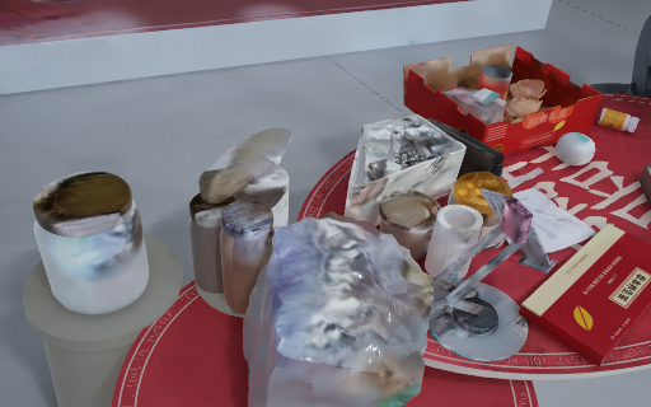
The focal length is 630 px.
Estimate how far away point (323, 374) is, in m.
0.749
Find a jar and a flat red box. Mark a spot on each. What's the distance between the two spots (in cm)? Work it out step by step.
Jar: at (78, 269), depth: about 90.2 cm
Flat red box: at (603, 282), depth: about 94.7 cm
Offset across the image: about 77.4 cm
Depth offset = 94.7 - 90.2 = 4.5 cm
Distance = sqrt(offset across the image^2 + depth offset^2) = sqrt(77.4^2 + 4.5^2) = 77.5 cm
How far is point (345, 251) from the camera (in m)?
0.880
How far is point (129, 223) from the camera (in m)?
0.920
